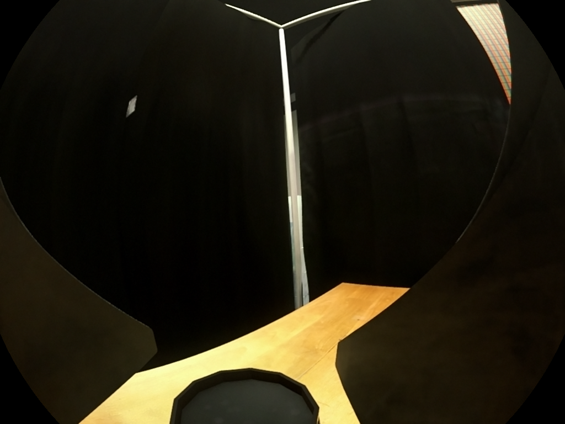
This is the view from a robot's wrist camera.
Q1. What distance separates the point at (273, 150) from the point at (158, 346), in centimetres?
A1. 77.5 cm

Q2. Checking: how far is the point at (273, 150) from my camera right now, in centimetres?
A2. 78.3 cm

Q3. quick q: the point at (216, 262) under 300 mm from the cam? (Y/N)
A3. N

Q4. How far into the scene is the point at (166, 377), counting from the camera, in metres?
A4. 0.195 m

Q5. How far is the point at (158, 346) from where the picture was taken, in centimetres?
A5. 44.8 cm

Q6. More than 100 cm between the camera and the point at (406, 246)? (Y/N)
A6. N

